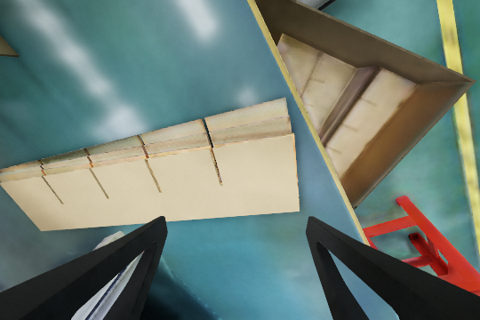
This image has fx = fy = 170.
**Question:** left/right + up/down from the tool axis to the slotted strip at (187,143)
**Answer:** Move 5.8 cm left and 2.2 cm up to align with the slotted strip at (187,143).

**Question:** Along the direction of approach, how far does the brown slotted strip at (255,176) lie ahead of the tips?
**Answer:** 9.1 cm ahead.

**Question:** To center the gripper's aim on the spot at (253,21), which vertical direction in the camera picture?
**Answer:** Go up to aim at the spot at (253,21).

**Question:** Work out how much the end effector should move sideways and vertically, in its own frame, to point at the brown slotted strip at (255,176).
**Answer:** To line the gripper up with the brown slotted strip at (255,176) in its own frame, it should move 2.1 cm right and 1.3 cm down.

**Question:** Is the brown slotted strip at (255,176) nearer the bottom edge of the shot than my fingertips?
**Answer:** No.

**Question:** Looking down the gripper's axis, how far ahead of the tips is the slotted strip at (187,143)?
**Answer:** That'd be 10.8 cm.

